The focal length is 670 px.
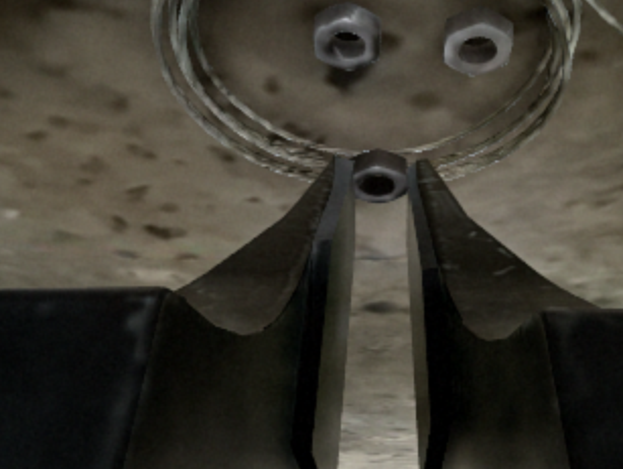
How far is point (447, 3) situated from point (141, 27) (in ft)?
0.215

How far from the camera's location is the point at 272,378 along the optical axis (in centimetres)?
6.9

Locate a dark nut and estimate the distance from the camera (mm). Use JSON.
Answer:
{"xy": [378, 183], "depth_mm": 152}

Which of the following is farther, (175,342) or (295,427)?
(295,427)

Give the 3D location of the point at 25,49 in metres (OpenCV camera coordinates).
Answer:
(-0.064, -0.042, 0.156)

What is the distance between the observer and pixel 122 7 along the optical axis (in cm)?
14.2

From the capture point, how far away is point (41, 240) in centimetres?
24.0

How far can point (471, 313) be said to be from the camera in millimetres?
69

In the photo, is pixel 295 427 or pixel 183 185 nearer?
pixel 295 427

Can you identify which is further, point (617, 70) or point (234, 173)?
point (234, 173)

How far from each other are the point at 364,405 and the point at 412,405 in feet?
0.091

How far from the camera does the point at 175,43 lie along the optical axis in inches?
5.49

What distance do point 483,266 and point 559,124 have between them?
89 millimetres

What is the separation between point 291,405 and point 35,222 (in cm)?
17.2

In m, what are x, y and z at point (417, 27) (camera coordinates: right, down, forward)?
(0.022, -0.043, 0.137)

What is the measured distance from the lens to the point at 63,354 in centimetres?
3.4

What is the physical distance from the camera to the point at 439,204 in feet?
0.365

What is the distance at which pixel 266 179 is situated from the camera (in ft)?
0.636
